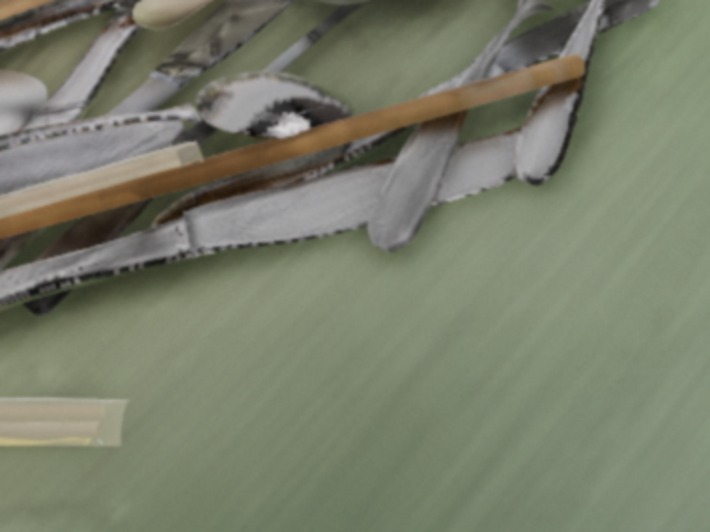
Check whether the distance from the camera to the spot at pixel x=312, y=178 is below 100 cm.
yes
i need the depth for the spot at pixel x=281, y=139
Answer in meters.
0.450 m
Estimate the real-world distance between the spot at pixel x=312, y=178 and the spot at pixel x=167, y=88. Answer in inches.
2.5 in
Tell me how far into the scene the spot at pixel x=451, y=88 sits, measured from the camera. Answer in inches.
18.8 in
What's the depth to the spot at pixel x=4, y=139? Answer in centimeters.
45.0 cm
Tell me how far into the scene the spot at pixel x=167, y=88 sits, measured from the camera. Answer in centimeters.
48.8 cm
